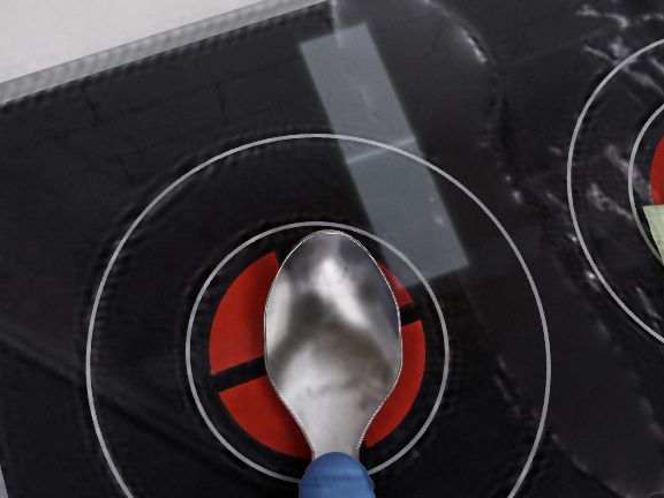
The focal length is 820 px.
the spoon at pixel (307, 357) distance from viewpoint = 188 mm
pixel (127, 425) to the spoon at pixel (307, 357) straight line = 44 mm
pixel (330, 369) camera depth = 187 mm
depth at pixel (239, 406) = 186 mm
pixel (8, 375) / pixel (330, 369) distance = 74 mm
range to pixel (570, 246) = 200 mm
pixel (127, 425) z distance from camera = 184 mm
